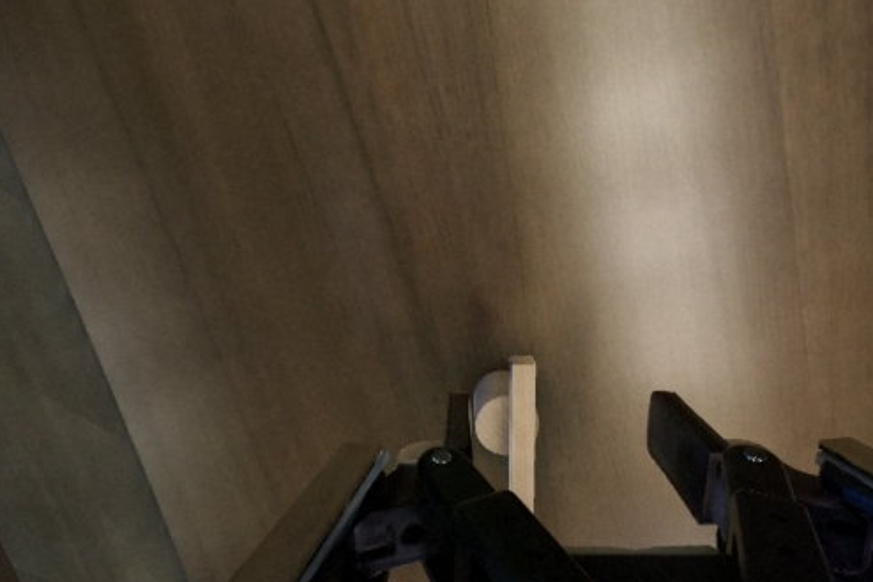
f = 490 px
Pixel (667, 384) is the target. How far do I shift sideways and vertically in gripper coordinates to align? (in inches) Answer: 3 right and 1 down
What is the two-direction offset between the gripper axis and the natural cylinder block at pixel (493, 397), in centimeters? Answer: 2 left and 2 down
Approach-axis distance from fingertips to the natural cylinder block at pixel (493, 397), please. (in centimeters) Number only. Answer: 5
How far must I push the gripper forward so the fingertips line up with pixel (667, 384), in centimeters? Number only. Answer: 8
